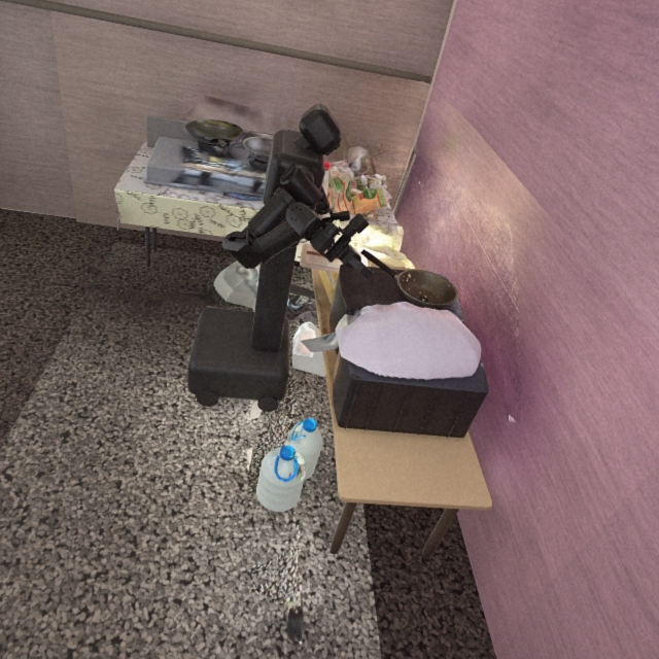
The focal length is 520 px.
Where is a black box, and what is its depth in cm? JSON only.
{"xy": [432, 413], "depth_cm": 178.6}
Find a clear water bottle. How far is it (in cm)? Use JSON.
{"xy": [271, 488], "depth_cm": 196.4}
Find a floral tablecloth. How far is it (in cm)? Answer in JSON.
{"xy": [211, 220], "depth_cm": 268.5}
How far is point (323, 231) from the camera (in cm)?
159.0
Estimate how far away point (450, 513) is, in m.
1.828
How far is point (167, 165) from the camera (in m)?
2.594
